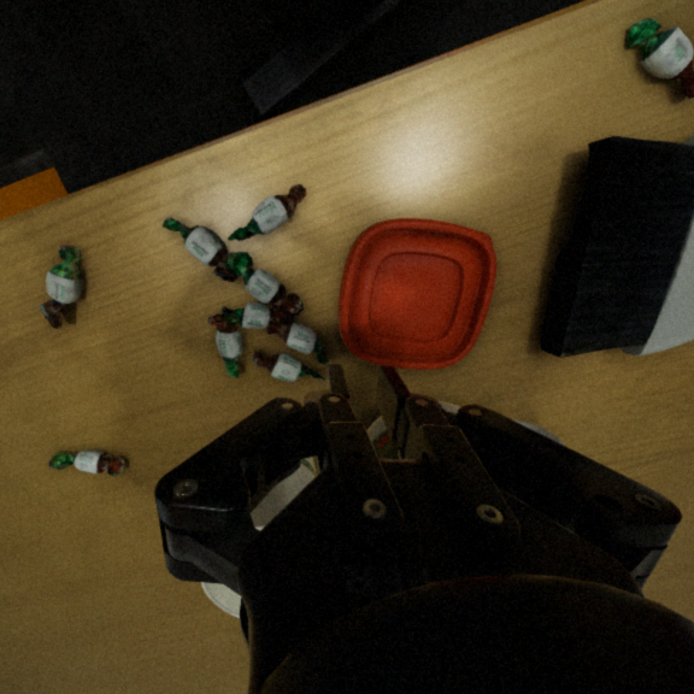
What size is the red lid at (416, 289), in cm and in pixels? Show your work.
Actual span ≈ 11.1 cm
Endpoints: (403, 368), (428, 219)
Apparent span = √((428 − 403)² + (368 − 219)²) = 151 px
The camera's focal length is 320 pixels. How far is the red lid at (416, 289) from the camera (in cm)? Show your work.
Depth = focal length × actual span ÷ apparent span = 320 × 11.1 ÷ 151 = 23.5 cm
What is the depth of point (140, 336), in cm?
26.4
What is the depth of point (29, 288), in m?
0.252
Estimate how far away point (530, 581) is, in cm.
3.9
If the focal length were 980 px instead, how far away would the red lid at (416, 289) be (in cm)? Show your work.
Depth = focal length × actual span ÷ apparent span = 980 × 11.1 ÷ 151 = 72.0 cm
